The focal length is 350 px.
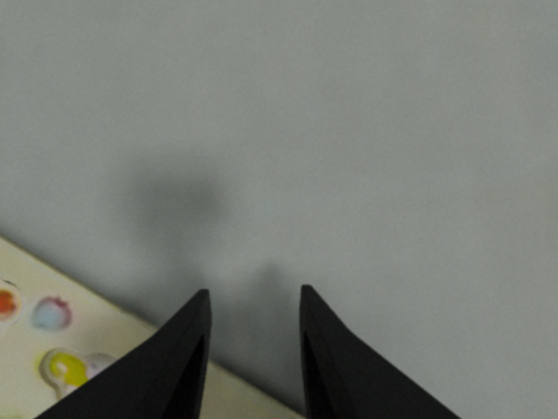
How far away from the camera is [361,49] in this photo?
0.172 metres

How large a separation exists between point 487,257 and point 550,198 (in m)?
0.040

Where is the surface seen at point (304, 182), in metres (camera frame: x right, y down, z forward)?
(0.011, -0.011, 0.165)

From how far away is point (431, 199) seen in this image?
0.544ft

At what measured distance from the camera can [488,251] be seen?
0.164 metres

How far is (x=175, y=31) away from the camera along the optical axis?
6.74 inches

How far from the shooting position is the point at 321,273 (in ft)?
0.528

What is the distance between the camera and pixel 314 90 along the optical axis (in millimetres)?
170

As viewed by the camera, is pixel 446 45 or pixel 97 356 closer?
pixel 97 356

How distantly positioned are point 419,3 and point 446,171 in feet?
0.259

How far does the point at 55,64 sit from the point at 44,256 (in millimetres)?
90

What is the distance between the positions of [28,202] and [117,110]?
6.0 centimetres

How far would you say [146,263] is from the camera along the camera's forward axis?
0.523 feet

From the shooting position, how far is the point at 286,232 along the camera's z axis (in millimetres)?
163

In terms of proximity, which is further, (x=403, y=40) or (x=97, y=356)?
(x=403, y=40)

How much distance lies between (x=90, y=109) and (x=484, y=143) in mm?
184

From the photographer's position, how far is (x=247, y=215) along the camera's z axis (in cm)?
16.3

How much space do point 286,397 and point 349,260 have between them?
0.070 meters

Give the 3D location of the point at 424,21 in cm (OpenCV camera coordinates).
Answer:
(6.7, -8.5, 17.4)

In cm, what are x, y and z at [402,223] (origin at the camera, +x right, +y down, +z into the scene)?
(5.7, 0.8, 16.4)
